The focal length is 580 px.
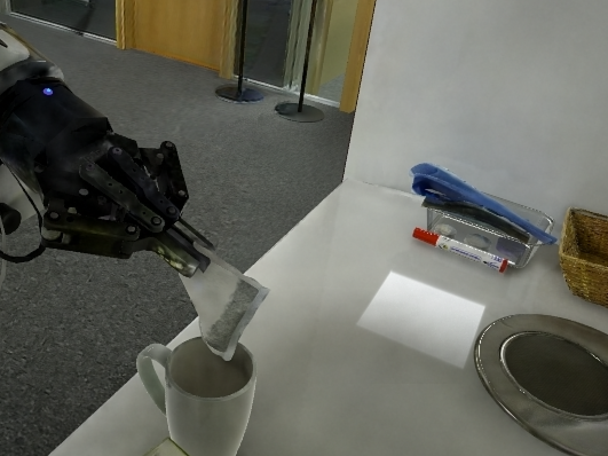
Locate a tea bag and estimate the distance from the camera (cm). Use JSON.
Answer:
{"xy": [224, 312], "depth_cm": 40.0}

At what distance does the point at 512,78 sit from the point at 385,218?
0.27 m

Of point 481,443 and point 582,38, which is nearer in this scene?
point 481,443

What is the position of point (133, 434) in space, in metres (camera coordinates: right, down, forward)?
(-0.148, 0.179, 0.503)

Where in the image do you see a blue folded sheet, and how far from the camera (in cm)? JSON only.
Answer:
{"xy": [423, 185], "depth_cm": 82.9}

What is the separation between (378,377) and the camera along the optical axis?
1.978 feet

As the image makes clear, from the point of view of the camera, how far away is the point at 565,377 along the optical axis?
63.4cm

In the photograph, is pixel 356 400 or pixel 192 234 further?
pixel 356 400

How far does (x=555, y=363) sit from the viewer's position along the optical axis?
65.1cm

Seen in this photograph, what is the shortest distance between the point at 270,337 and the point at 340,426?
0.13 meters

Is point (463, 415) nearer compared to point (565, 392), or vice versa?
point (463, 415)

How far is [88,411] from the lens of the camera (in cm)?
160.6

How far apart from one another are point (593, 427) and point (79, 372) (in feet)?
4.93

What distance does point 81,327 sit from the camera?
6.189ft

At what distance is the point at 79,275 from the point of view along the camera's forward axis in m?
2.11

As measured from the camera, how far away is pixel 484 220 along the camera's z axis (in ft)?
2.62

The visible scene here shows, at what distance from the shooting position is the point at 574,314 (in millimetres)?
746

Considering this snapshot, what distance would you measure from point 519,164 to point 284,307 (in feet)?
1.45

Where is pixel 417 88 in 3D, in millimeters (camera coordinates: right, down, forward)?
(173, -213, 897)
